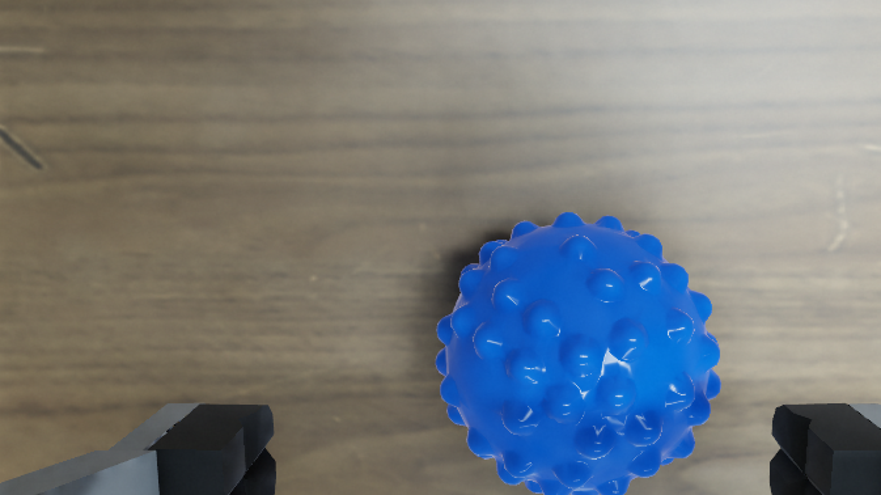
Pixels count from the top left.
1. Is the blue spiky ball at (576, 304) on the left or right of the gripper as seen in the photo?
Right.
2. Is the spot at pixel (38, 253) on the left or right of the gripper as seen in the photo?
Left.
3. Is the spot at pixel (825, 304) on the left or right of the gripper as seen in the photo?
Right.
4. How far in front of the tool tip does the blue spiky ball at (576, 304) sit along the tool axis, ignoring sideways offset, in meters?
0.021 meters.
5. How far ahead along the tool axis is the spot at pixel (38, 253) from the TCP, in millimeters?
70 millimeters.
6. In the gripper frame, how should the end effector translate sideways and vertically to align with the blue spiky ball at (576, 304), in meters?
Right by 0.011 meters; up by 0.017 meters.
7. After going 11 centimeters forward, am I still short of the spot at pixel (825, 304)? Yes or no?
No.
